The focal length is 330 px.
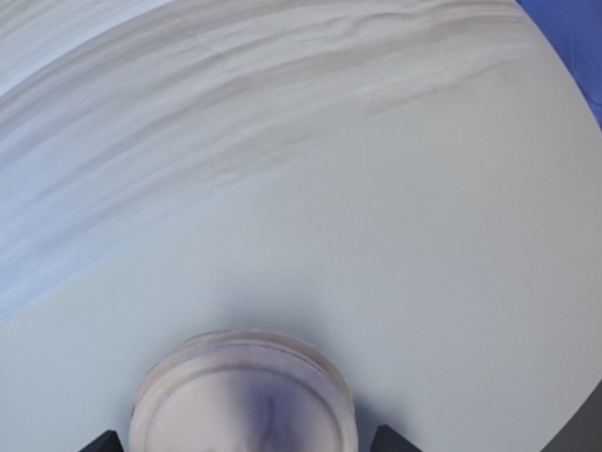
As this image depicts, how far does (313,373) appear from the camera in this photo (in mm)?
95

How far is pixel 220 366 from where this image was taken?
3.58 inches

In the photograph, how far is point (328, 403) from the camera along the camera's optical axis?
9.4 centimetres

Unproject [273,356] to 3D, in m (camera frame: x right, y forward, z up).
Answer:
(-0.008, 0.094, -0.040)

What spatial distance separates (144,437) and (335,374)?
0.235 ft

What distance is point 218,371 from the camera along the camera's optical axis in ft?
0.300

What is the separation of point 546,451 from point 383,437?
1.614 metres

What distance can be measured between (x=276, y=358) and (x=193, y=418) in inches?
1.33

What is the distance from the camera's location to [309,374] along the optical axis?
0.310 feet

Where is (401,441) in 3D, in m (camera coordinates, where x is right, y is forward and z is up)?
(0.033, 0.081, -0.064)

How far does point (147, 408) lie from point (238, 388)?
0.101 feet

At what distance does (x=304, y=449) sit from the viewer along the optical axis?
9.1cm

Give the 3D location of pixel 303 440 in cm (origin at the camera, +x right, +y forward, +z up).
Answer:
(0.3, 9.1, -6.9)

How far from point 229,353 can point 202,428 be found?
0.092 ft

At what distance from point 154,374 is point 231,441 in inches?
1.74

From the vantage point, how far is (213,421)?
8.8 cm

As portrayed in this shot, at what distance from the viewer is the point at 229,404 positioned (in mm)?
90

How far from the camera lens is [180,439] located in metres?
0.085
